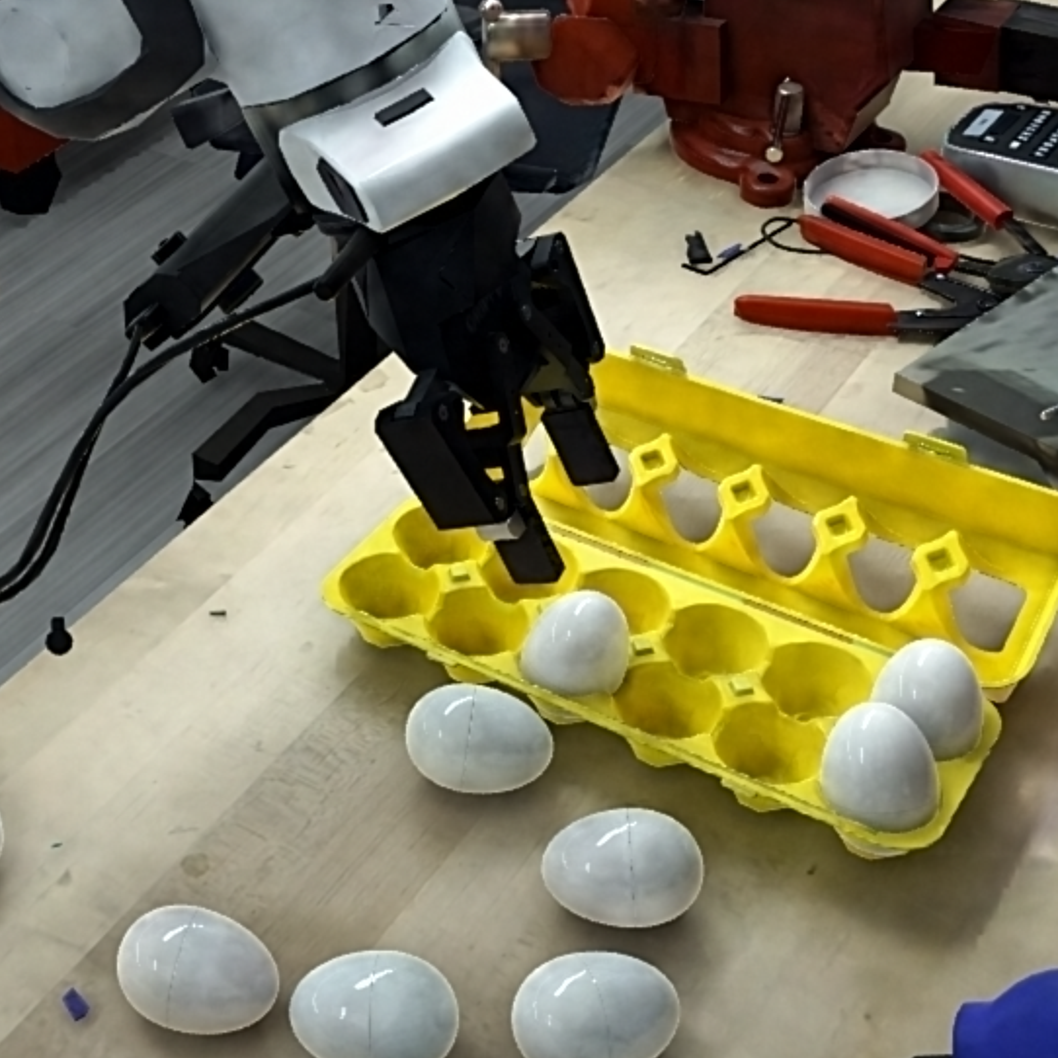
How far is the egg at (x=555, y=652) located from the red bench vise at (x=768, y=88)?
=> roughly 21.6 inches
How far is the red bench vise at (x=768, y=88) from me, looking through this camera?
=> roughly 47.6 inches
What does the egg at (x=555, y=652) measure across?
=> roughly 1.8 inches
